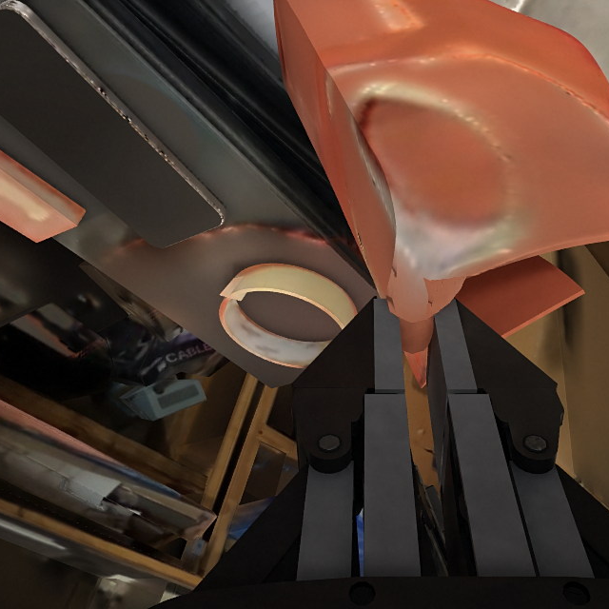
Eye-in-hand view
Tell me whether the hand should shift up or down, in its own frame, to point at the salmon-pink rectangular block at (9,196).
down

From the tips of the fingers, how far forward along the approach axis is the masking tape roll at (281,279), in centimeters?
approximately 23.8 cm

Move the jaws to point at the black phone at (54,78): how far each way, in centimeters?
left by 17.8 cm, up by 2.9 cm

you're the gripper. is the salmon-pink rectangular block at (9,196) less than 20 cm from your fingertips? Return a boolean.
false

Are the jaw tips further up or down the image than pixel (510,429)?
up

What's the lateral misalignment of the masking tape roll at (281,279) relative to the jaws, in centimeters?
left by 7.2 cm

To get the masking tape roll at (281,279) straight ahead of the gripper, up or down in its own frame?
down

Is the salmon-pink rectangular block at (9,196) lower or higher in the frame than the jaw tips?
higher

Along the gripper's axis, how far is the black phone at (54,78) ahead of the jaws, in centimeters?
approximately 20.9 cm

